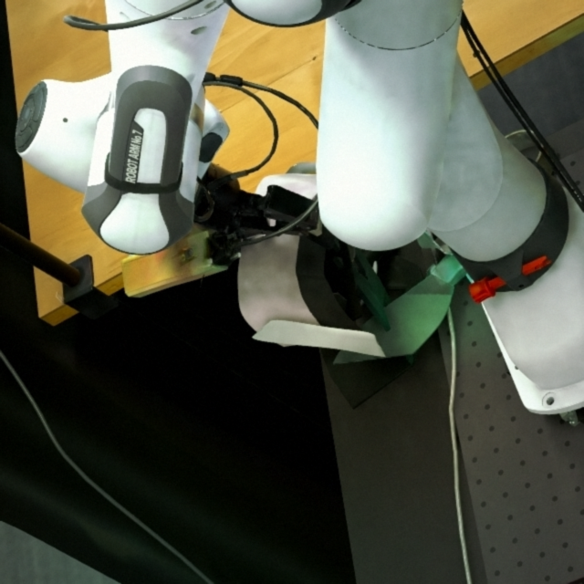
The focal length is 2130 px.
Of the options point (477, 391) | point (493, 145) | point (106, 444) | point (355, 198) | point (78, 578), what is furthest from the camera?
point (78, 578)

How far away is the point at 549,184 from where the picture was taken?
78.40 inches

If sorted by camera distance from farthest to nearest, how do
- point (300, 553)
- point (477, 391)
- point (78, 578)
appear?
point (78, 578) > point (300, 553) > point (477, 391)

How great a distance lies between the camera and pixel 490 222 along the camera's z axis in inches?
76.45

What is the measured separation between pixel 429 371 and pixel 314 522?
2.861 ft

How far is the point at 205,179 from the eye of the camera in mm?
2038

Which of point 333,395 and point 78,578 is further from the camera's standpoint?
point 78,578

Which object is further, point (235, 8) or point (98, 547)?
point (98, 547)

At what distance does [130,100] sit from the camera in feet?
5.688

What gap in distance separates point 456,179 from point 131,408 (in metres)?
0.953

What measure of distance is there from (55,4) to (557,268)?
106.8 centimetres

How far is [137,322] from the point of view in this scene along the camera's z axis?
290.3cm

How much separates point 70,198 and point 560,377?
84.3 cm

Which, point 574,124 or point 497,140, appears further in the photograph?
point 574,124

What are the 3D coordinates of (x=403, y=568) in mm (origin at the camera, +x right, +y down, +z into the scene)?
(113, 280, 2155)

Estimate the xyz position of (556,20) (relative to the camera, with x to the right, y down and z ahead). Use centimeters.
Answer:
(28.7, -29.5, 230.9)

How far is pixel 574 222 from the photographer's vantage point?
2.012 meters

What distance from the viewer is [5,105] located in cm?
284.4

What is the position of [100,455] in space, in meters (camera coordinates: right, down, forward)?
(-0.237, 0.203, 2.640)

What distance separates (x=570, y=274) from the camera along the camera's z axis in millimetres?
1994

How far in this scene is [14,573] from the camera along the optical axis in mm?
3672

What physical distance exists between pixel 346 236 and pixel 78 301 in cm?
80.9

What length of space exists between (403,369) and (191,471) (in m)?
0.651
